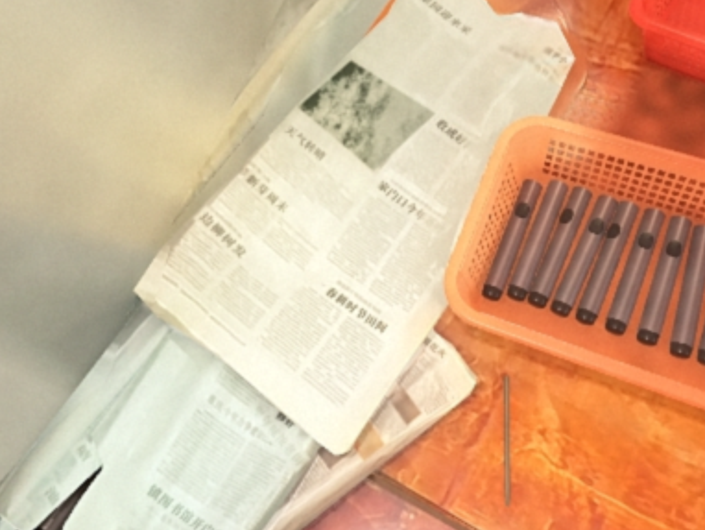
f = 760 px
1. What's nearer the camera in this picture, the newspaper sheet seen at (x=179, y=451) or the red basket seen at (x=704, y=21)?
the newspaper sheet
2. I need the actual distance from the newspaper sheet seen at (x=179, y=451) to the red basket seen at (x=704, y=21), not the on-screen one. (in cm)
about 80.4 cm
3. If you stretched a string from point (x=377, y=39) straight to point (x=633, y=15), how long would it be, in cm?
about 29.2 cm
